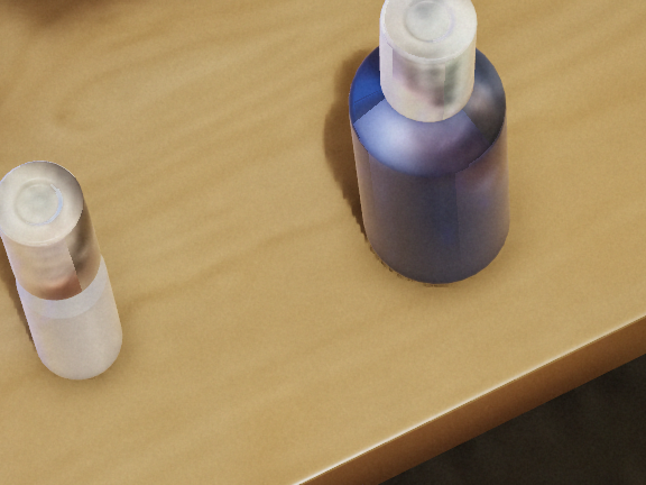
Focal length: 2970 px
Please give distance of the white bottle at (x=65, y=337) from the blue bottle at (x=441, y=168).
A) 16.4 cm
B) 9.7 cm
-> B)
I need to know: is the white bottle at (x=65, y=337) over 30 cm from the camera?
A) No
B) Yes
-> B)
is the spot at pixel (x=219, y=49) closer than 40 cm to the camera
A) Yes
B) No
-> B)
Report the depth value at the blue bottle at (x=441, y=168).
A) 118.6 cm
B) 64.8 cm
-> B)
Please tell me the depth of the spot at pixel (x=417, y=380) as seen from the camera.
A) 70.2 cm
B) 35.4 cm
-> A)
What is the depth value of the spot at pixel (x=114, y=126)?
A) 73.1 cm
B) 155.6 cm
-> A)
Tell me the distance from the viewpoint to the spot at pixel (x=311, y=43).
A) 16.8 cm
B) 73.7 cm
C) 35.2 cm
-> B)
